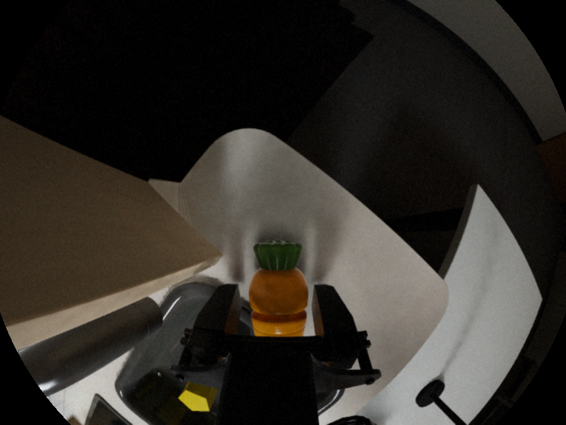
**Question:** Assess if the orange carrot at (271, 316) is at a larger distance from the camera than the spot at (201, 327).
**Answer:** yes

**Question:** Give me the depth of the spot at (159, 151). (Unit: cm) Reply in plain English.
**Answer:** Relative to the camera, the spot at (159, 151) sits at a depth of 72.8 cm.

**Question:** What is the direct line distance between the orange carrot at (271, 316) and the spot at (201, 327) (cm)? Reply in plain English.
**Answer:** The estimated distance from the spot at (201, 327) to the orange carrot at (271, 316) is 4.4 cm.

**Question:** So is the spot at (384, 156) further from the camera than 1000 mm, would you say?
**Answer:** no

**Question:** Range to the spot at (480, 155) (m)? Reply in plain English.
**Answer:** The z-distance from the camera to the spot at (480, 155) is 0.750 m.

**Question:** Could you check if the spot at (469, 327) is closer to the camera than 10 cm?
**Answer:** no

